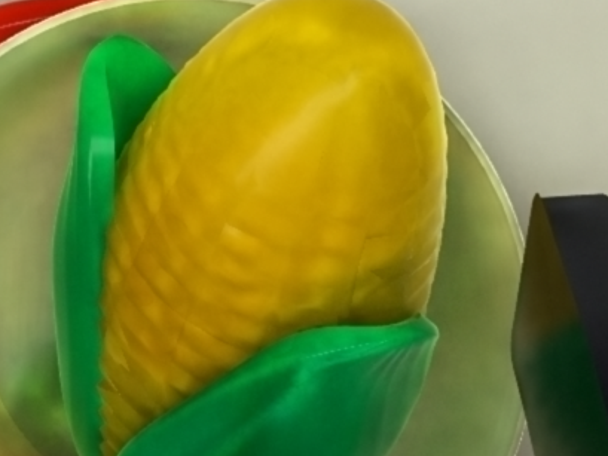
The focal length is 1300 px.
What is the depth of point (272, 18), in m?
0.131
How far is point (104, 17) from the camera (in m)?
0.152
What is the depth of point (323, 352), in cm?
12.8
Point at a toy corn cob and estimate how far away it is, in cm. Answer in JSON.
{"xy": [256, 318], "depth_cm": 13.3}
